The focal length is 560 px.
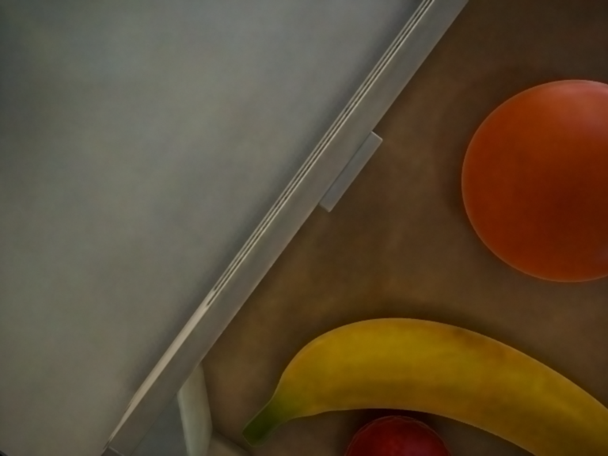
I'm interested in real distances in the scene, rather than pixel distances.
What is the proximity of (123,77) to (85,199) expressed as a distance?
5.4cm

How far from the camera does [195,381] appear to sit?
229mm

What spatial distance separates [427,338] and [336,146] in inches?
3.38

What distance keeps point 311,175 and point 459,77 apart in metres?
0.09

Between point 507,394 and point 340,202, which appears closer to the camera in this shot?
point 507,394

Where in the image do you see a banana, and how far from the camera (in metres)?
(554, 416), 0.217 metres

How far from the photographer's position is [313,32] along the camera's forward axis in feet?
0.77

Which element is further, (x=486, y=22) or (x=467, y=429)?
(x=467, y=429)

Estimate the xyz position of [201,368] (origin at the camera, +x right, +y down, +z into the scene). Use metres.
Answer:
(-0.045, 0.062, 0.245)

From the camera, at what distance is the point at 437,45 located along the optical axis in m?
0.23

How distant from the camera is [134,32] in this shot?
0.757ft

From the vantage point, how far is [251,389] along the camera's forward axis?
25.1cm

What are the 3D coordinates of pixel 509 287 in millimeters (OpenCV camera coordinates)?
(91, 26, 248)

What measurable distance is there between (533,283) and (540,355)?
0.112ft

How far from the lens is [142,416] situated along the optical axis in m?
0.20

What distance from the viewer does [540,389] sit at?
219 millimetres

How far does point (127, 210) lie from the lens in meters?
0.24

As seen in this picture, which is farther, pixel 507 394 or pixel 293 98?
pixel 293 98
